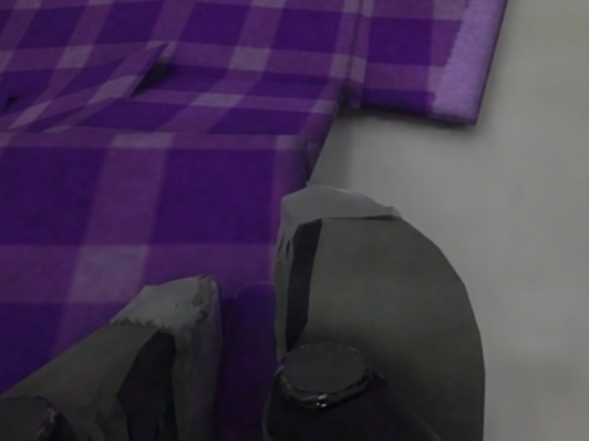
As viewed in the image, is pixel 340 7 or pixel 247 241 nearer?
pixel 247 241

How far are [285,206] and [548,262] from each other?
13.0 cm

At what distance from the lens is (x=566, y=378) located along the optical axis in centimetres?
14.6

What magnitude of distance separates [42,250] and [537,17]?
0.676ft

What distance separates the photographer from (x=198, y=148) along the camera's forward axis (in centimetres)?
12.4

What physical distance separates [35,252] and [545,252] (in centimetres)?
15.0

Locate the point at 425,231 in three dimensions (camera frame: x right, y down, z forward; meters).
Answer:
(0.047, 0.004, 0.173)

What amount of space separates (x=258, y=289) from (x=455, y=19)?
0.17 metres

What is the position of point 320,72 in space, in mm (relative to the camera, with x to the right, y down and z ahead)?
(10, -59, 196)

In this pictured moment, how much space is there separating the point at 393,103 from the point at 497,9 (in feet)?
0.22

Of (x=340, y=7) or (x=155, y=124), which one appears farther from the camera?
(x=340, y=7)

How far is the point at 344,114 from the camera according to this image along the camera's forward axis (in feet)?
0.66

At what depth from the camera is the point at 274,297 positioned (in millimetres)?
89

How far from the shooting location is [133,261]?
11.1cm

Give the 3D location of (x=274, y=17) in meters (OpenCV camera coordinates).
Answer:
(-0.008, -0.088, 0.216)

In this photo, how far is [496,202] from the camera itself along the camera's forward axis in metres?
0.17

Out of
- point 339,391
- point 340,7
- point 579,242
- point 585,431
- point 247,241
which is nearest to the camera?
point 339,391

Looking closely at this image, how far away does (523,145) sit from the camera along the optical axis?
0.594ft

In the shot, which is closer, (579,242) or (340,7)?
(579,242)

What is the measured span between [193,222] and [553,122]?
145mm

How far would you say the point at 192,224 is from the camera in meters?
0.11

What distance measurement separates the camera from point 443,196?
17.8 cm

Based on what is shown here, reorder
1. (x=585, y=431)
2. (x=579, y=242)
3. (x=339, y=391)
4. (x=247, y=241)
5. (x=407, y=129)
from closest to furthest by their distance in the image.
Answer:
(x=339, y=391) → (x=247, y=241) → (x=585, y=431) → (x=579, y=242) → (x=407, y=129)
